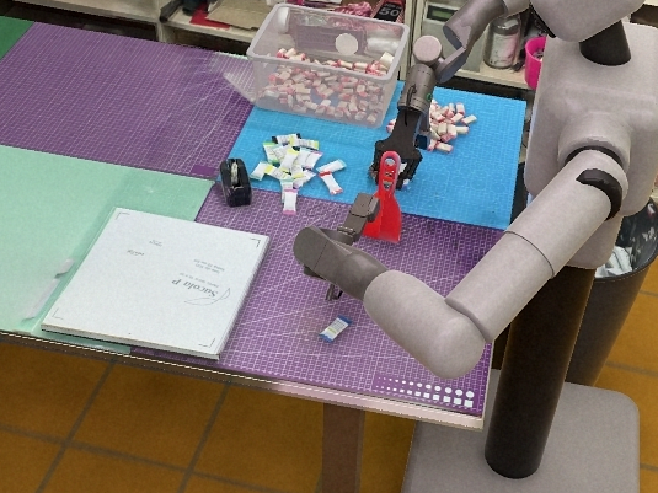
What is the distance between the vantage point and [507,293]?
1.209m

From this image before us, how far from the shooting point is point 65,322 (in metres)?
1.663

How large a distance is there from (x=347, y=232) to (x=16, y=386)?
136.5 centimetres

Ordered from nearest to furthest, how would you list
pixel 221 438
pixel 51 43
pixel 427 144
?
pixel 427 144 → pixel 51 43 → pixel 221 438

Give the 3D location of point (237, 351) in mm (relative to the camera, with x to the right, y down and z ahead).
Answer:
(-151, 175, 1649)

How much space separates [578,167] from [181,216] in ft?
2.872

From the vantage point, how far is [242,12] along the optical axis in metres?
2.972

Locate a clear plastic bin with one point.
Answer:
(352, 102)

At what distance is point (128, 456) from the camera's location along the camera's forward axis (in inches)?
95.63

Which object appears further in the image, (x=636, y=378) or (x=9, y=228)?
(x=636, y=378)

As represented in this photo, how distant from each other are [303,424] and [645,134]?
1422 millimetres

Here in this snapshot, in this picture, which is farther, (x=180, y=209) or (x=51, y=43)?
(x=51, y=43)

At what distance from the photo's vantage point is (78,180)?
76.89 inches

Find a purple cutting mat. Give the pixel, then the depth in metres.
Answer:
(52, 80), 2.191 metres

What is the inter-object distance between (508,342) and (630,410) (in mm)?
546

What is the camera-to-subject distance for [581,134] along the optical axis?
1.296 m

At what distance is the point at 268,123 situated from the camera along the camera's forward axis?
6.876 ft

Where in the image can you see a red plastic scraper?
(385, 231)

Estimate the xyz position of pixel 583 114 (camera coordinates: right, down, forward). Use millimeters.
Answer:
(360, -186, 1325)

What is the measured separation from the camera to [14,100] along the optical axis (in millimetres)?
2135
